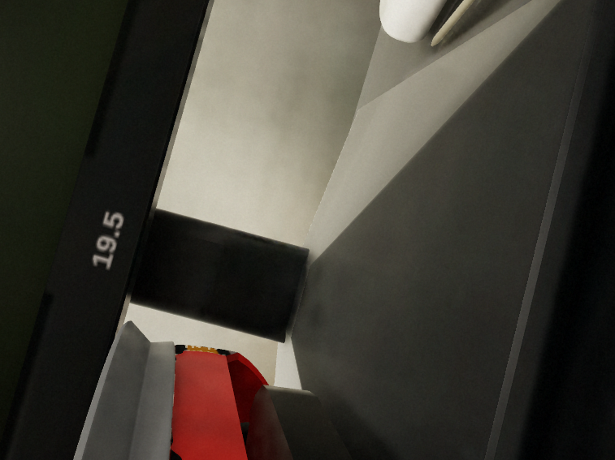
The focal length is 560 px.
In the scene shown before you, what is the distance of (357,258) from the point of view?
18.0 cm

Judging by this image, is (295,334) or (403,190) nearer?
(403,190)

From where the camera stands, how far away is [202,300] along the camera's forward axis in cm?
21.0

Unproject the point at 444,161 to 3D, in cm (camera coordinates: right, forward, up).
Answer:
(3.5, 15.4, 1.8)

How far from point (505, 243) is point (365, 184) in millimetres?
77

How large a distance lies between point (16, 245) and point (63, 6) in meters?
0.073

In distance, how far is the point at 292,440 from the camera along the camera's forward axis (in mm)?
129

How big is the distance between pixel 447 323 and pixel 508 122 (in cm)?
4.9

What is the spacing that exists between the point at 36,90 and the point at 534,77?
0.433 ft

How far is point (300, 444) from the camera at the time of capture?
0.421 feet

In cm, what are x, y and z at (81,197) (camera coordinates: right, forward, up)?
(-6.6, 15.4, 0.9)

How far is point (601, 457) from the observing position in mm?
106

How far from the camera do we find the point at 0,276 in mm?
153

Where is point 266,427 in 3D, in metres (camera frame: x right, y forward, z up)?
(-0.012, 0.151, -0.052)

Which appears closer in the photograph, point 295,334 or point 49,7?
point 49,7

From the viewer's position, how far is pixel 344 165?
249mm

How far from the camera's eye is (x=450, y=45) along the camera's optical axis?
221mm

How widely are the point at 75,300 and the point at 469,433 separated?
0.347 feet

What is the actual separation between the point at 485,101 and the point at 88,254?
0.114 m

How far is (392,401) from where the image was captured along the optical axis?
0.148 metres
